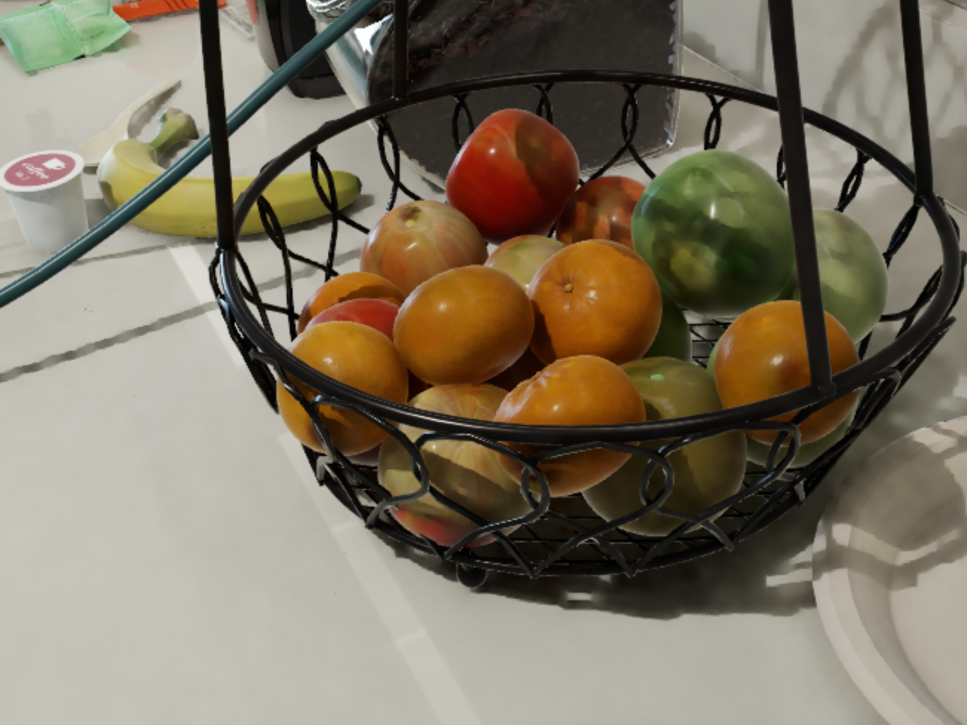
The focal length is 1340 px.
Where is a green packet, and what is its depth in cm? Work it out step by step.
Location: (89, 21)
Opposite edges: (7, 46), (115, 14)
Size in pixels = sqrt((115 - 7)^2 + (46 - 14)^2) = 113 px
True size ≈ 8.8 cm
Distance = focal length * true size / size in pixels = 1340 * 8.8 / 113 = 104.4 cm
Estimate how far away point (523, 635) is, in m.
0.514
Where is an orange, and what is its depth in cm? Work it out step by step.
Location: (493, 315)
Opposite edges: (402, 356), (527, 294)
Size in pixels = sqrt((527 - 402)^2 + (356 - 294)^2) = 140 px
True size ≈ 5.3 cm
Distance = focal length * true size / size in pixels = 1340 * 5.3 / 140 = 50.7 cm
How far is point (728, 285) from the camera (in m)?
0.552
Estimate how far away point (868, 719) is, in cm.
47.1
